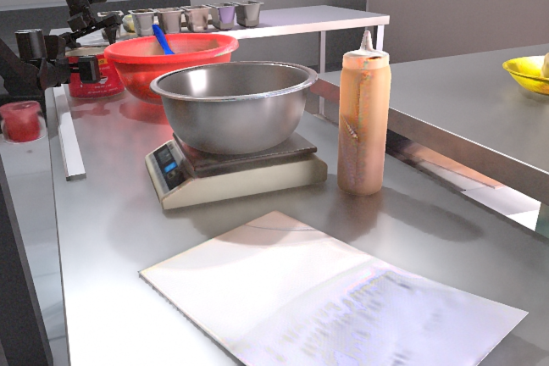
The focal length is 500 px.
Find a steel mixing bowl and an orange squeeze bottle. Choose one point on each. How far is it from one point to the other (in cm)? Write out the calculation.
Steel mixing bowl: at (232, 97), depth: about 62.4 cm
Orange squeeze bottle: at (364, 102), depth: about 64.9 cm
Offset in the image plane: about 17.2 cm
Depth offset = 64.9 - 62.4 = 2.5 cm
Distance = sqrt(offset in the image plane^2 + depth offset^2) = sqrt(17.2^2 + 2.5^2) = 17.4 cm
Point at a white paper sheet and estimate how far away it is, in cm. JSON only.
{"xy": [374, 305], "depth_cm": 48.0}
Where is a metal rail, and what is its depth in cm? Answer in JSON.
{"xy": [66, 129], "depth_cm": 103.1}
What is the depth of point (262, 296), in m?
0.497
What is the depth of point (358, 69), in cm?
63.9
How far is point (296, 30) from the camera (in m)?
2.271
